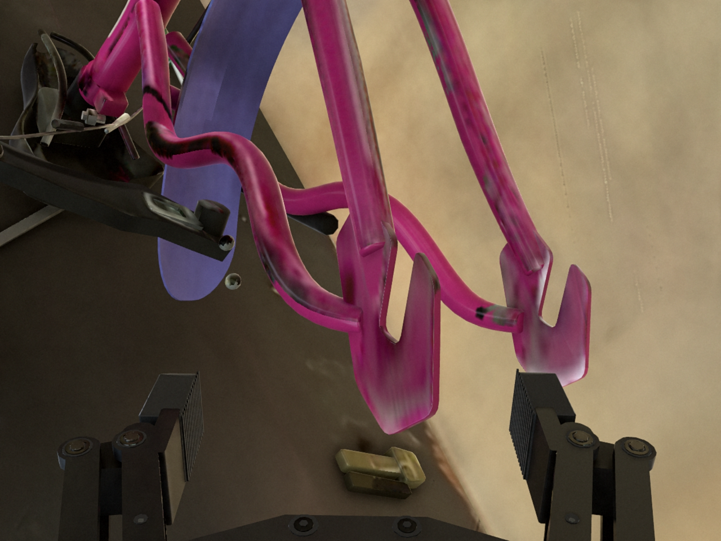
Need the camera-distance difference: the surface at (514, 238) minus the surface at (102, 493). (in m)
0.223 metres
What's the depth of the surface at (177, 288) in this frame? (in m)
0.465 metres
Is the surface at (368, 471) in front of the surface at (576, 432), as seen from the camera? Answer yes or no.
No
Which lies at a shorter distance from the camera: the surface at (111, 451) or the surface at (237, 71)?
The surface at (111, 451)
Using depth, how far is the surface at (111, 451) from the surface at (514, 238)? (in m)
0.258 metres
